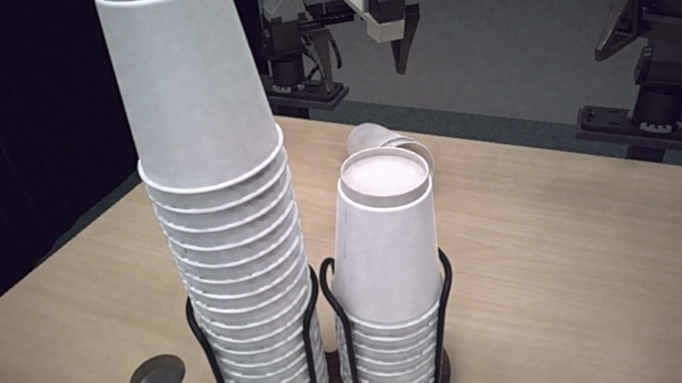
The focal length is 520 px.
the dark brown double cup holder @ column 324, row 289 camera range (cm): 39.2
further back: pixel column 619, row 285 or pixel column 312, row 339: pixel column 619, row 285
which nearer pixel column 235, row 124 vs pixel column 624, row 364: pixel column 235, row 124
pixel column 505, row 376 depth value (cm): 46.9
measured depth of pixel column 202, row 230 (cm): 30.2
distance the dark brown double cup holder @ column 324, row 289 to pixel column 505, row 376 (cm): 19.9
